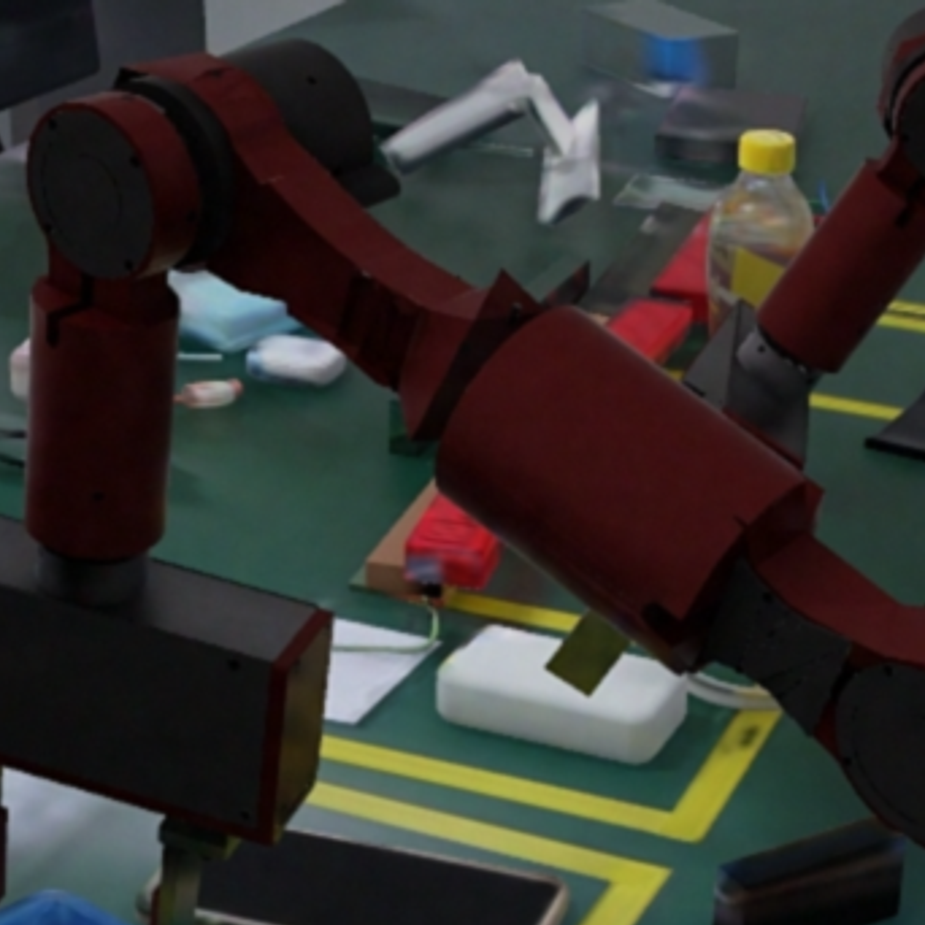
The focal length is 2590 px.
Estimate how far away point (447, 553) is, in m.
1.380
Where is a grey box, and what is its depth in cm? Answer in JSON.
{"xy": [666, 55], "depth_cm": 235.6}
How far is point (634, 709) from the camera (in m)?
1.260
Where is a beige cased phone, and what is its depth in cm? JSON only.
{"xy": [269, 912], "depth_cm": 112.0}
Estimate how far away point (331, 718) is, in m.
1.297
